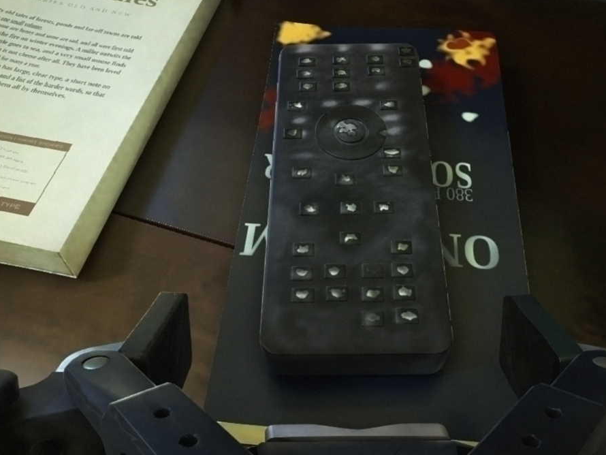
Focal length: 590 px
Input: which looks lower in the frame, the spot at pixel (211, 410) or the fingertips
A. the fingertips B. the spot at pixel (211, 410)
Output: B
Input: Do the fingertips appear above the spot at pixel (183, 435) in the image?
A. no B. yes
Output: B
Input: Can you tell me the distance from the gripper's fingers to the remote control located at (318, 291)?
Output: 1.4 centimetres
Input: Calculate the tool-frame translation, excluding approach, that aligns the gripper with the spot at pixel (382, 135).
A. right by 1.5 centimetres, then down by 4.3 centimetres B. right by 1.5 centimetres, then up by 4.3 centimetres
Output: B
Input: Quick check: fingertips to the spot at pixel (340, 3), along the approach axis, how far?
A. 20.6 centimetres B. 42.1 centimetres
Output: A
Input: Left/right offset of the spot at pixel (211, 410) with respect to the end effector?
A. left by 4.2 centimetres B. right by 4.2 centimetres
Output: A
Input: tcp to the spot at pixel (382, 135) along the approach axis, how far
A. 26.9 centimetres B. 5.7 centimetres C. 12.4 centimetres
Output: B
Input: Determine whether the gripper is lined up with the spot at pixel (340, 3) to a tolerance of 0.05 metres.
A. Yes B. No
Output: B
